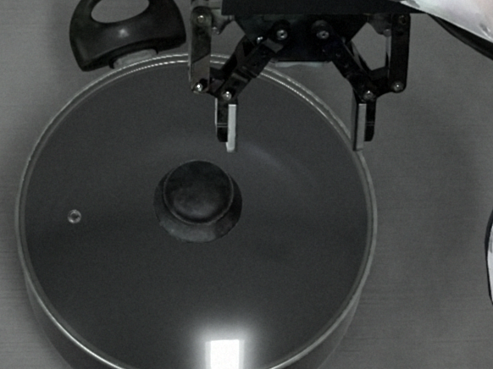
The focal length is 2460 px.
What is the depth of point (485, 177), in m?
1.833
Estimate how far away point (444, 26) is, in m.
1.266
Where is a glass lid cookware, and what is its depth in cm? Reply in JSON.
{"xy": [217, 302], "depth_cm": 164.3}
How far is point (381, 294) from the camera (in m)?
1.791
